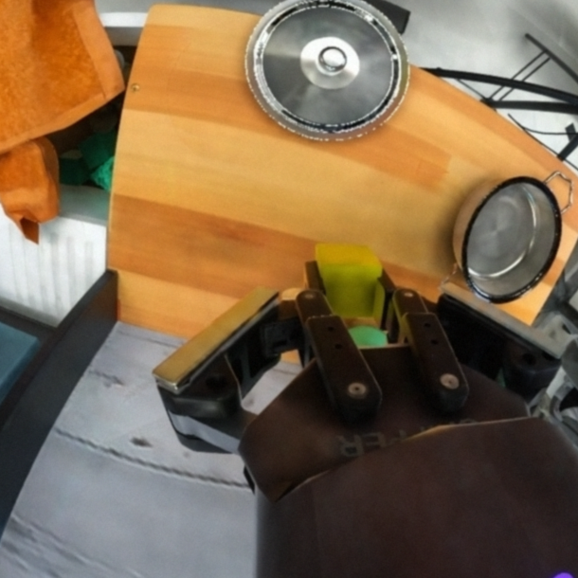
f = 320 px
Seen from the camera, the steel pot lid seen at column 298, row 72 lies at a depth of 0.157 m.
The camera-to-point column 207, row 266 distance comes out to 0.224 m.
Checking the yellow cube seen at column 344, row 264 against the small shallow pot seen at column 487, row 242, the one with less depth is the yellow cube.
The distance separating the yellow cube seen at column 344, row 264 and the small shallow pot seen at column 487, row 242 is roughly 0.152 m.
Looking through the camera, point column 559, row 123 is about 0.623 m away.
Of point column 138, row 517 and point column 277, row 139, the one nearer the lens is point column 138, row 517.
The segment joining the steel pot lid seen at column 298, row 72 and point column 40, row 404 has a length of 0.243 m.
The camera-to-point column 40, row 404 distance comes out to 0.130 m.
